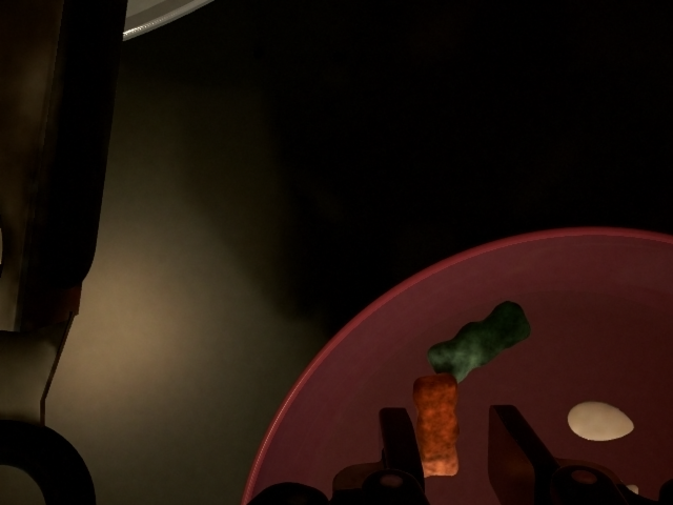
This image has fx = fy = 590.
Tell me by how much the green sweet seen at (469, 354) is farther from the camera than pixel (45, 294). Report lengths in cm. Round it.
about 9 centimetres

For my depth test, please say which of pixel (541, 459) and the pumpkin seed seen at (588, 423) is the farther object.
the pumpkin seed seen at (588, 423)

depth of the orange sweet seen at (436, 409)
Report lengths in cm. Round it.
about 16 centimetres

If I'm looking through this camera, how far away is pixel (663, 128) (cm)? Round it.
about 17 centimetres

